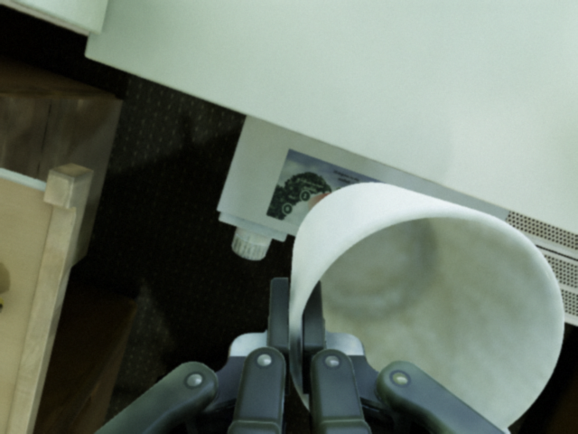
What's the camera depth reading for the point at x=398, y=371?
[A] 111 mm [B] 243 mm [C] 51 mm
A

What's the camera depth reading for the point at x=494, y=224?
[A] 186 mm [B] 124 mm
B

What's the camera depth reading for the point at x=169, y=243?
[A] 3671 mm [B] 2435 mm [C] 1071 mm [D] 1615 mm
C

What's the camera depth reading for the point at x=202, y=265?
[A] 1091 mm [B] 1800 mm [C] 4898 mm [D] 2969 mm
A

What's the camera depth reading for the point at x=26, y=395?
[A] 382 mm [B] 267 mm
A

What's the camera depth reading for the point at x=538, y=5?
[A] 55 mm [B] 234 mm [C] 484 mm [D] 114 mm
B

What's the depth to the point at x=508, y=356?
[A] 310 mm [B] 155 mm
B

